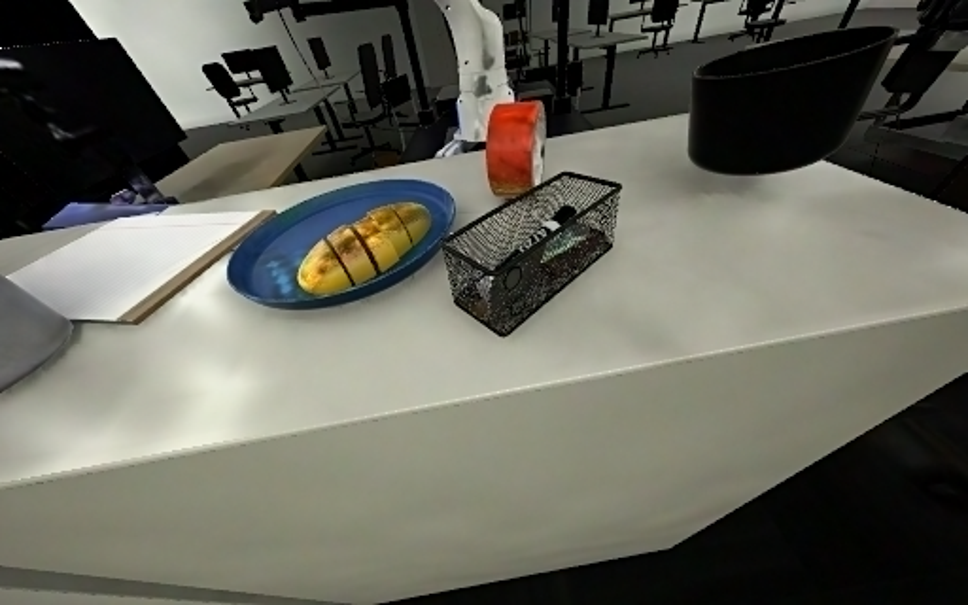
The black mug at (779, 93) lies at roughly 23.5cm from the camera.
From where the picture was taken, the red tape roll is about 31.7cm away.
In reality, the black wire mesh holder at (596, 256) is 8.5cm wide.
